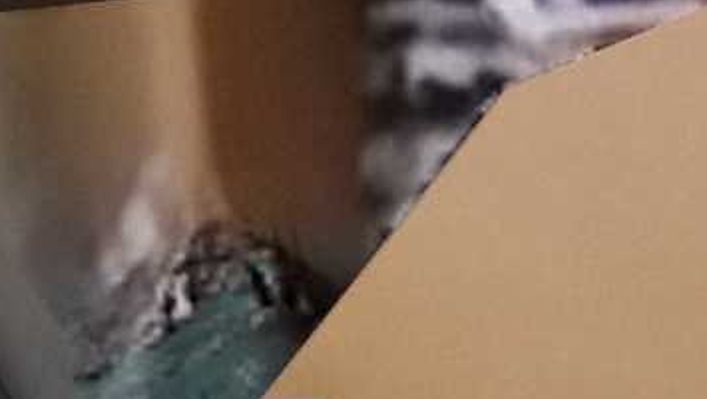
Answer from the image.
Depth of the spot at (526, 196) from the viewer?
A: 40 millimeters B: 83 millimeters C: 173 millimeters

C

What distance is the spot at (610, 86) from the camera at?
A: 442 millimeters B: 175 millimeters C: 278 millimeters D: 702 millimeters

B

Is the spot at (566, 154) more distant from the camera than 300 millimeters?
A: Yes B: No

B

